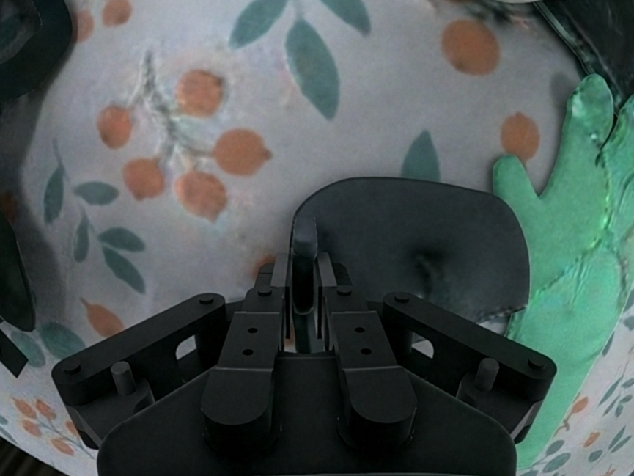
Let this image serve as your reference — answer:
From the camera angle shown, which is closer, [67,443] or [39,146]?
[39,146]

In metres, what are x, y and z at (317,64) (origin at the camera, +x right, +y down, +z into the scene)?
(0.001, -0.071, 0.134)

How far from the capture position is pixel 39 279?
0.157 metres

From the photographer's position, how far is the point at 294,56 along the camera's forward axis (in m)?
0.132

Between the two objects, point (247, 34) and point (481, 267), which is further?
point (481, 267)

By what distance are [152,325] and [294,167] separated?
0.087 meters

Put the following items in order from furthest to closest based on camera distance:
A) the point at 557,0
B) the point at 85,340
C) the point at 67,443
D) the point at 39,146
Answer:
1. the point at 67,443
2. the point at 85,340
3. the point at 39,146
4. the point at 557,0

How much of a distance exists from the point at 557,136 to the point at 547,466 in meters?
0.304

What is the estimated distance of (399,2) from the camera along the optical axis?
126 mm

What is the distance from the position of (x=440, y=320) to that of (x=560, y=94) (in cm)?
13.7

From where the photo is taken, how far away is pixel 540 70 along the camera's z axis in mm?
136

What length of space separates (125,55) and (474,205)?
17.3 centimetres

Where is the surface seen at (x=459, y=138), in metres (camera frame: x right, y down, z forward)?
(0.065, -0.044, 0.146)

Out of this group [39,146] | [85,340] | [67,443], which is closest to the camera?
[39,146]

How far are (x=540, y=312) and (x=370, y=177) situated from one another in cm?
12.7

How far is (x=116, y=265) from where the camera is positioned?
15.7cm

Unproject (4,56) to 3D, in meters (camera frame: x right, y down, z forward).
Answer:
(-0.165, -0.096, 0.117)

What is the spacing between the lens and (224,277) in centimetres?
16.1

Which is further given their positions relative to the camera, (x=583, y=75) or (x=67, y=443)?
(x=67, y=443)

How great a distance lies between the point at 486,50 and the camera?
133 mm

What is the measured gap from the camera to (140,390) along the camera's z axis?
0.074 metres

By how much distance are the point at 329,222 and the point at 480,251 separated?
0.075 metres

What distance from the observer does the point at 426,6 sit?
12.7cm
